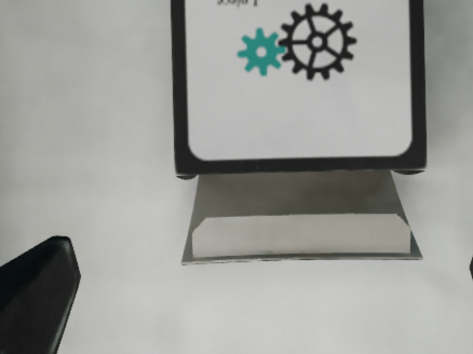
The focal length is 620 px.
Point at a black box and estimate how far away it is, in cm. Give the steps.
Position in the image: (262, 64)
Edge pixels: (173, 112), (425, 107)
Size in pixels = sqrt((425 - 173)**2 + (112 - 107)**2) = 252 px
True size ~ 5.8 cm
Depth = focal length * true size / size in pixels = 620 * 5.8 / 252 = 14.3 cm
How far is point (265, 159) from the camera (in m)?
0.142
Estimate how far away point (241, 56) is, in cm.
14.2
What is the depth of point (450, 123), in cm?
18.9
